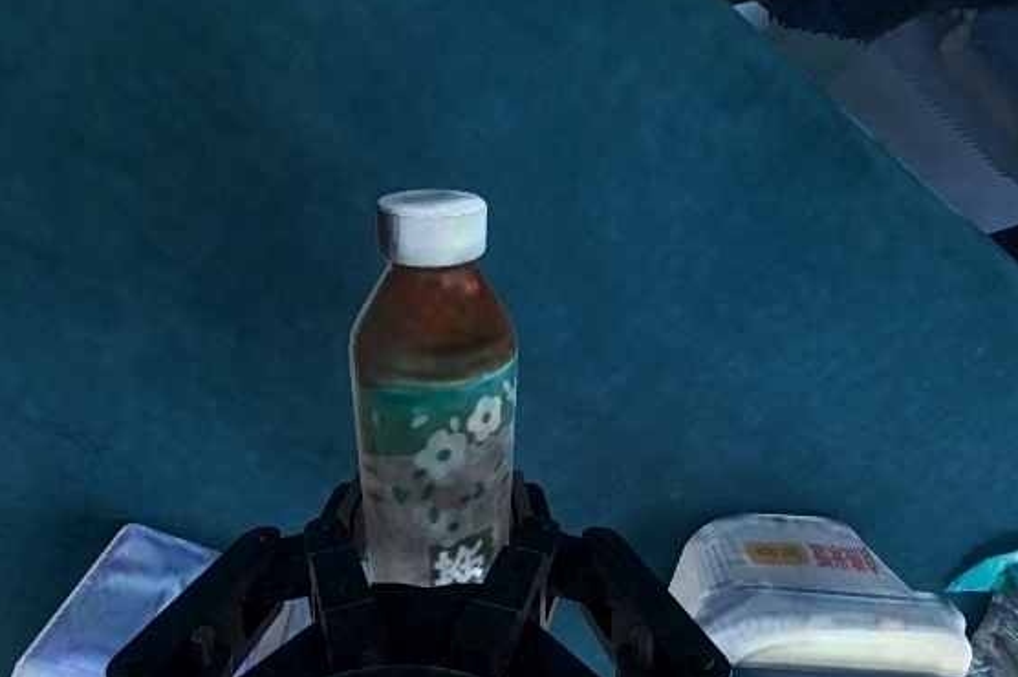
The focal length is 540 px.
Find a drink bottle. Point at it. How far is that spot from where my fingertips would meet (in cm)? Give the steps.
Where the fingertips would meet: at (439, 498), depth ≈ 21.2 cm
Drink bottle: at (433, 346), depth ≈ 14.4 cm
Ahead = object depth - fingertip depth = 14.4 - 21.2 = -6.8 cm
Right of the fingertips ≈ 0.1 cm
Down from the fingertips ≈ -6.5 cm
Distance = √(ahead² + right² + down²) = √((-6.8)² + 0.1² + (-6.5)²) = 9.4 cm
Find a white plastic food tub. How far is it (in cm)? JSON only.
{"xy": [777, 538], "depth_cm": 35.1}
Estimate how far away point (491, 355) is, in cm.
15.0
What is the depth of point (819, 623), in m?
0.30
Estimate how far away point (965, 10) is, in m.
0.37
